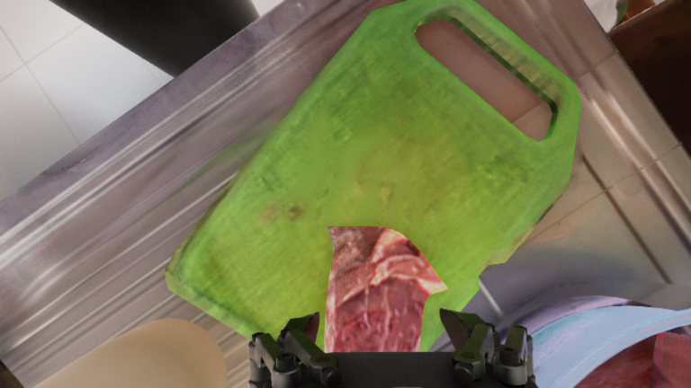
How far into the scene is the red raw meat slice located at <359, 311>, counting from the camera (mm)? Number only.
226
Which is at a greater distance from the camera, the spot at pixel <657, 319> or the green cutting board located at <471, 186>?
green cutting board located at <471, 186>
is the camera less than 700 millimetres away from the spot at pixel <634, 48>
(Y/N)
Y
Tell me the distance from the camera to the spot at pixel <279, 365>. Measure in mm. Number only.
107
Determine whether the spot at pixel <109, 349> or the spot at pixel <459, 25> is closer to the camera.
spot at pixel <109, 349>
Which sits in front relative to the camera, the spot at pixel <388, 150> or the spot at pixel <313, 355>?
spot at pixel <313, 355>
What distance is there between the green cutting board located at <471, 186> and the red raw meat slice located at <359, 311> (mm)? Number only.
124
